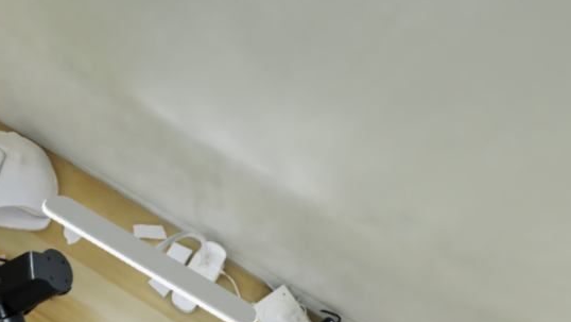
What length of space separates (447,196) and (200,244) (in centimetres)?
52.7

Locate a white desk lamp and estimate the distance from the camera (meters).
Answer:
(121, 242), 0.527 meters

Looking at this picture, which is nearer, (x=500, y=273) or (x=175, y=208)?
(x=500, y=273)

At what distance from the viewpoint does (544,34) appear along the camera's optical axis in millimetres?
325

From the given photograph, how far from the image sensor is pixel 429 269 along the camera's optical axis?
1.989ft

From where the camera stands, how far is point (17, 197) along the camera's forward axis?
0.785 meters

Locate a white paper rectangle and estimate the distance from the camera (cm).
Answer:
[143, 230], 87.3 cm

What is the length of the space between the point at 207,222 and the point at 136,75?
31.5 cm

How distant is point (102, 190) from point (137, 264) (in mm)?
438

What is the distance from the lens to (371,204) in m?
0.564

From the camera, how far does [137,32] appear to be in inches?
21.18

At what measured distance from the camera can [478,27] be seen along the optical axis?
0.344 metres

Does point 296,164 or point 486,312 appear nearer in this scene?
point 296,164

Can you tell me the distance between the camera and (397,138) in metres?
0.466

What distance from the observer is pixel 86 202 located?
88.6cm

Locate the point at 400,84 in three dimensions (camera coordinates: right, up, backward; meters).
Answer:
(0.104, 0.069, -0.416)

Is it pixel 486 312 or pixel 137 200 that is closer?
pixel 486 312

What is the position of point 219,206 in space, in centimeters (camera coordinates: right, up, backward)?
(-10.7, -7.3, -75.9)

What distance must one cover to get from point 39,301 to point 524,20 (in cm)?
60.4
